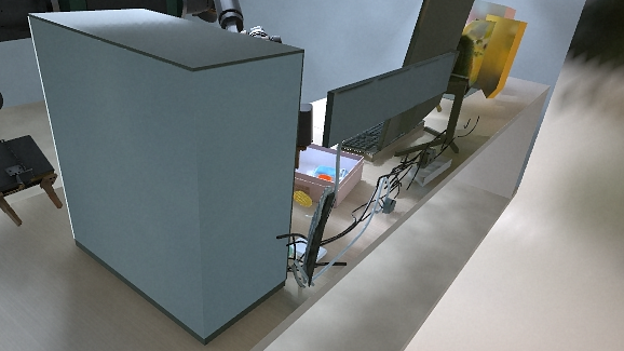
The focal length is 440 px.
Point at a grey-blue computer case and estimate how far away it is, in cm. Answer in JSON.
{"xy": [149, 147], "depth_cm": 60.0}
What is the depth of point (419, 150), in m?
1.469
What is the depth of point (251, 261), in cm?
72.1
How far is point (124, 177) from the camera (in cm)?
67.2
